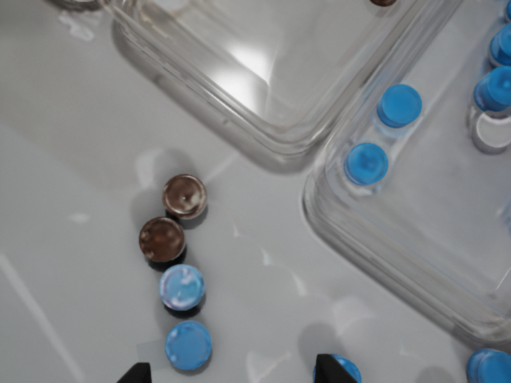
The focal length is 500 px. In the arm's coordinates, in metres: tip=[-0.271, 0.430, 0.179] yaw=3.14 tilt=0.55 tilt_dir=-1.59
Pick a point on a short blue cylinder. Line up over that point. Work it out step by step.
Short blue cylinder: at (394, 107)
Going straight down, the gripper lands at: (234, 319)
Error right in the image ≈ 0.073 m
Error up in the image ≈ 0.095 m
Image right, in the arm's axes = (cos(yaw), sin(yaw)) = (cos(3.14), sin(3.14)) = (-1.000, 0.002)
Image up, in the arm's axes = (-sin(yaw), cos(yaw)) = (-0.002, -1.000)
Move = error right · image right + error up · image up = 0.073 · (-1.000, 0.002) + 0.095 · (-0.002, -1.000) = (-0.073, -0.095) m
Goal = tip + move = (-0.271, 0.430) + (-0.073, -0.095) = (-0.344, 0.335) m
Distance to move = √((-0.073)² + (-0.095)²) = 0.120 m
Lined up before the move (within 0.02 m)? 0.120 ≥ 0.02, so no
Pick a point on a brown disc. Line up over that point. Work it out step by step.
Brown disc: at (163, 241)
Going straight down, the gripper lands at: (234, 319)
Error right in the image ≈ -0.031 m
Error up in the image ≈ 0.035 m
Image right, in the arm's axes = (cos(yaw), sin(yaw)) = (cos(3.14), sin(3.14)) = (-1.000, 0.002)
Image up, in the arm's axes = (-sin(yaw), cos(yaw)) = (-0.002, -1.000)
Move = error right · image right + error up · image up = -0.031 · (-1.000, 0.002) + 0.035 · (-0.002, -1.000) = (0.031, -0.035) m
Goal = tip + move = (-0.271, 0.430) + (0.031, -0.035) = (-0.240, 0.395) m
Distance to move = √(0.031² + (-0.035)²) = 0.047 m
Lined up before the move (within 0.02 m)? 0.047 ≥ 0.02, so no
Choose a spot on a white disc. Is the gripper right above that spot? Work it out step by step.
White disc: at (494, 131)
Going straight down, the gripper lands at: (234, 319)
Error right in the image ≈ 0.121 m
Error up in the image ≈ 0.086 m
Image right, in the arm's axes = (cos(yaw), sin(yaw)) = (cos(3.14), sin(3.14)) = (-1.000, 0.002)
Image up, in the arm's axes = (-sin(yaw), cos(yaw)) = (-0.002, -1.000)
Move = error right · image right + error up · image up = 0.121 · (-1.000, 0.002) + 0.086 · (-0.002, -1.000) = (-0.121, -0.086) m
Goal = tip + move = (-0.271, 0.430) + (-0.121, -0.086) = (-0.392, 0.344) m
Distance to move = √((-0.121)² + (-0.086)²) = 0.148 m
Lined up (within 0.02 m)? 0.148 ≥ 0.02, so no
